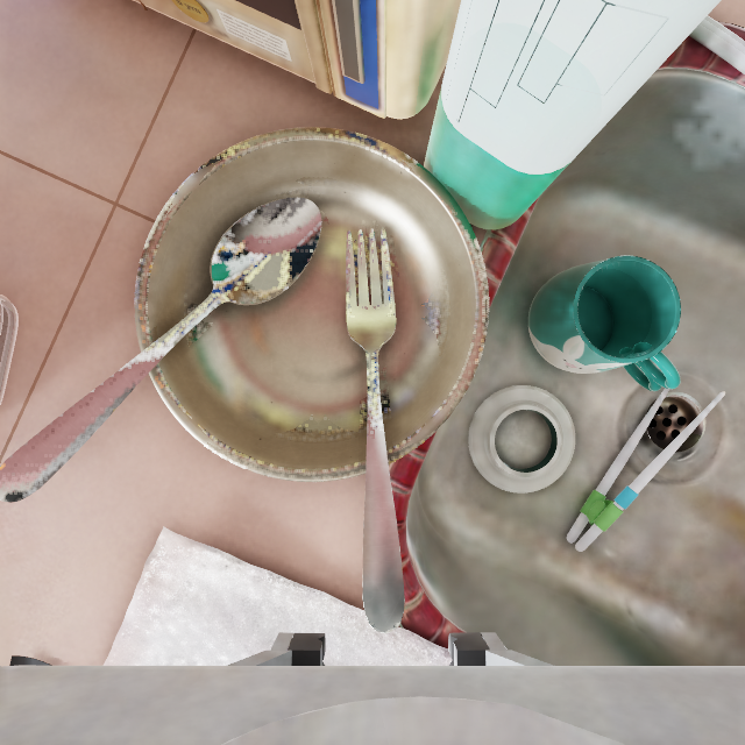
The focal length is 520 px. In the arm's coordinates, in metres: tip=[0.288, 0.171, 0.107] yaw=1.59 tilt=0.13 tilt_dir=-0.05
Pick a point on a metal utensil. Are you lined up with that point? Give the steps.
Metal utensil: pixel (384, 555)
Spot straight below the gripper: (384, 585)
Gap right in the picture ≈ 0.000 m
Gap up in the picture ≈ 0.012 m
Picture right, in the arm's axes = (cos(yaw), sin(yaw)) = (cos(1.59), sin(1.59)) = (-0.019, 1.000)
Picture up, in the arm's axes = (-sin(yaw), cos(yaw)) = (-1.000, -0.019)
Move = gap right × picture right + gap up × picture up = 0.000 × (-0.019, 1.000) + 0.012 × (-1.000, -0.019) = (-0.012, 0.000) m
Goal = tip + move = (0.288, 0.171) + (-0.012, 0.000) = (0.276, 0.171) m
Distance to move = √((-0.012)² + 0.000²) = 0.012 m
Lined up (within 0.02 m)? 0.012 < 0.02, so yes
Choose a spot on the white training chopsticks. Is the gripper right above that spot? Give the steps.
White training chopsticks: pixel (607, 510)
Spot straight below the gripper: (384, 585)
Gap right in the picture ≈ 0.172 m
Gap up in the picture ≈ -0.013 m (as if seen from straight overhead; perspective puts the point's pixel above the landing spot)
Picture right, in the arm's axes = (cos(yaw), sin(yaw)) = (cos(1.59), sin(1.59)) = (-0.019, 1.000)
Picture up, in the arm's axes = (-sin(yaw), cos(yaw)) = (-1.000, -0.019)
Move = gap right × picture right + gap up × picture up = 0.172 × (-0.019, 1.000) + (-0.013) × (-1.000, -0.019) = (0.010, 0.172) m
Goal = tip + move = (0.288, 0.171) + (0.010, 0.172) = (0.298, 0.343) m
Distance to move = √(0.010² + 0.172²) = 0.172 m
Lined up (within 0.02 m)? 0.172 ≥ 0.02, so no
